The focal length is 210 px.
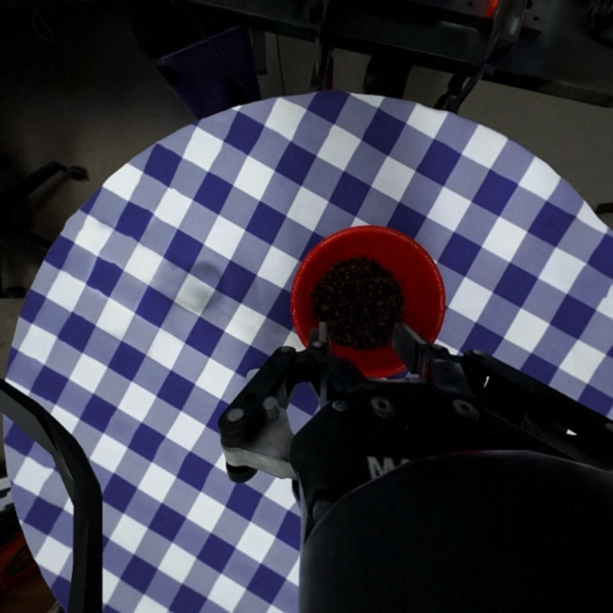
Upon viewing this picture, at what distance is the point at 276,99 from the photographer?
271 mm

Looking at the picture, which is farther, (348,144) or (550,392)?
(348,144)

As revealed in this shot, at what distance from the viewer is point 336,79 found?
0.975 meters

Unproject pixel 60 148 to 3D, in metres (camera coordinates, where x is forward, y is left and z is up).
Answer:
(1.021, 1.200, 0.770)

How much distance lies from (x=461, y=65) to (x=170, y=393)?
56.2 centimetres

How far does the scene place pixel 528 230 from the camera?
265 millimetres

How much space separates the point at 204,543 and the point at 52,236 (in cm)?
150.6

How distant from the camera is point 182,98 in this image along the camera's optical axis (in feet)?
2.398

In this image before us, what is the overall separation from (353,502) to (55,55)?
78.50 inches

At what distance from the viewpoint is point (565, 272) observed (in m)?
0.265

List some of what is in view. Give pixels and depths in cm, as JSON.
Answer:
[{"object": "red bowl", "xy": [416, 260], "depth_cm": 22.5}, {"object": "desk chair", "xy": [7, 205], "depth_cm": 87.9}]

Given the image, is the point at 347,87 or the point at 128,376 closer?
the point at 128,376

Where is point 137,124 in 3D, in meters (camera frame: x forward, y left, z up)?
(1.007, 0.814, 0.879)

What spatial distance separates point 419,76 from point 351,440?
4.956 ft

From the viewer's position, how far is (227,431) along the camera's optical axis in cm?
6.7

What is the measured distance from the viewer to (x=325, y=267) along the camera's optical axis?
257 mm

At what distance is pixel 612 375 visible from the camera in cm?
26.7

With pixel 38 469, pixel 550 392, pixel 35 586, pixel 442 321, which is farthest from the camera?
pixel 35 586
